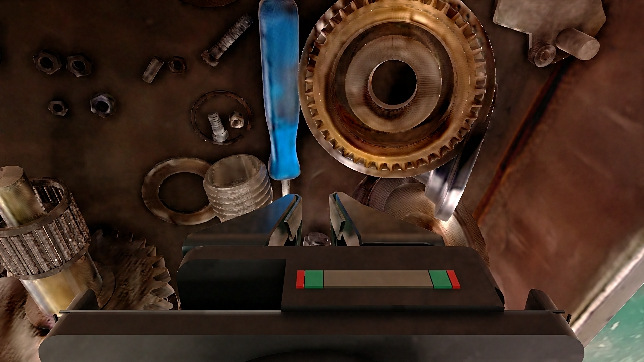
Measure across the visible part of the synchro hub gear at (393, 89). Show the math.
Real size ≈ 9.2 cm
Opposite edges: (298, 89), (494, 89)
Size in the image = 494 - 298 = 196 px
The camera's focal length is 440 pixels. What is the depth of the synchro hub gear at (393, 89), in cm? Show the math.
Distance = focal length · real size / size in the image = 440 · 9.2 / 196 = 20.7 cm
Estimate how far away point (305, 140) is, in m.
0.261
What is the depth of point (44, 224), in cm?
18.1
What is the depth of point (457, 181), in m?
0.211
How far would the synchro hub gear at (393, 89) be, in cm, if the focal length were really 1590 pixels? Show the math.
Distance = focal length · real size / size in the image = 1590 · 9.2 / 196 = 74.6 cm
